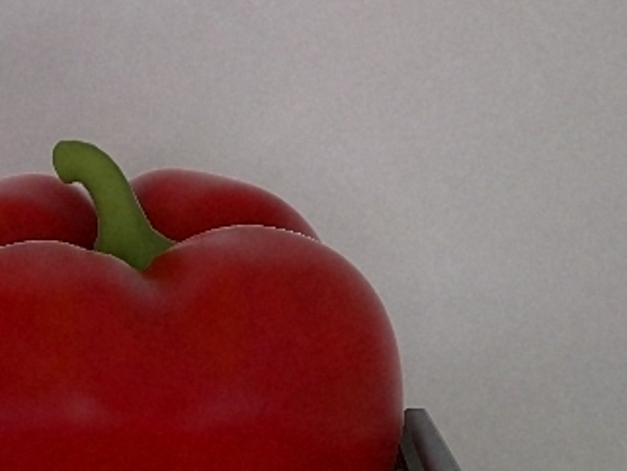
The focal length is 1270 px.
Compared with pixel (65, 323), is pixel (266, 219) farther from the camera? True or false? true
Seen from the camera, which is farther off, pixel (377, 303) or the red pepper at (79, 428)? pixel (377, 303)
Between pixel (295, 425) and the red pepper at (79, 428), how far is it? 27 mm
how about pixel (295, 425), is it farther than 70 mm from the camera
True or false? true
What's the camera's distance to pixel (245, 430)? 154 mm
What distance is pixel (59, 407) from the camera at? 148 mm
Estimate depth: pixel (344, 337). 163 mm
